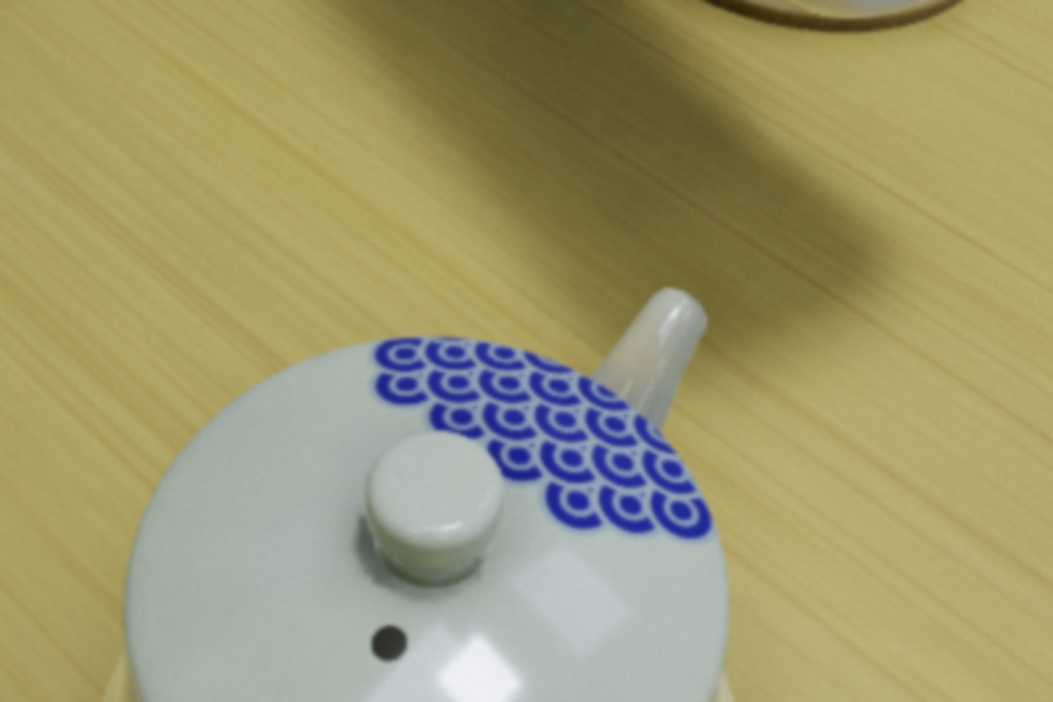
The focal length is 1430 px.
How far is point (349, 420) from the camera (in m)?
0.157
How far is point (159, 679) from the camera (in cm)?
13.9
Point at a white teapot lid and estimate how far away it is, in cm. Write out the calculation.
Pixel: (423, 537)
Opposite edges: (124, 608), (727, 608)
Size in the image = 727 - 124 = 603 px
Physical size ≈ 6.2 cm
Depth = focal length · physical size / size in the image = 1430 · 6.2 / 603 = 14.7 cm
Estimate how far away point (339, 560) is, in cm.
14.4
